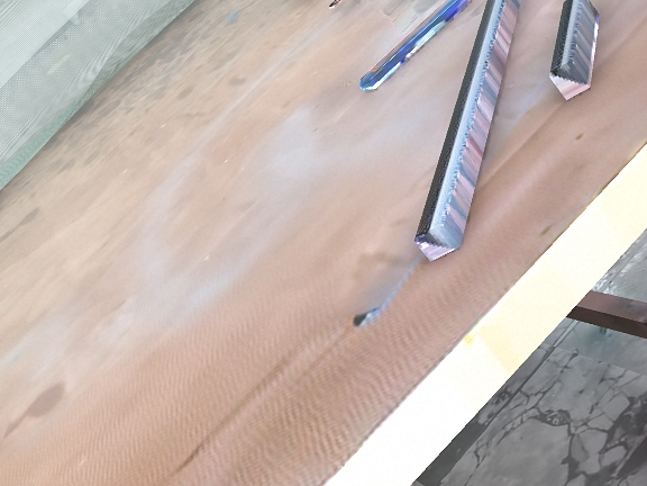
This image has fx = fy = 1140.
pixel 45,194–pixel 349,307 distance (millimeters): 595
farthest of pixel 11,340 and pixel 249,61: pixel 249,61
d(pixel 140,197, pixel 249,61) (millimeters): 142
pixel 494,271 distance from lens (millimeters): 323
depth to pixel 45,194 (millimeters): 915
depth at pixel 351,25 (millimeters): 665
farthest of pixel 140,197 and pixel 349,307: pixel 140,197
distance pixel 11,340 to pixel 351,25 (millimeters): 264
